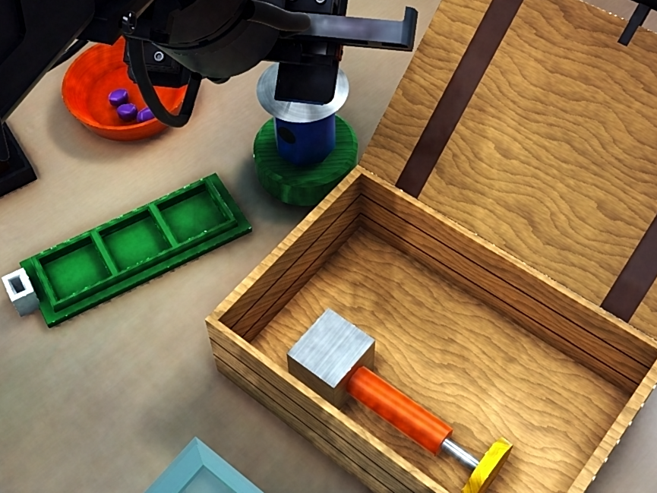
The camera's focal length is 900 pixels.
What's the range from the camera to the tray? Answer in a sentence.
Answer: Its depth is about 58.9 centimetres.
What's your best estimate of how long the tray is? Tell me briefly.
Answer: Somewhere around 15.7 centimetres.
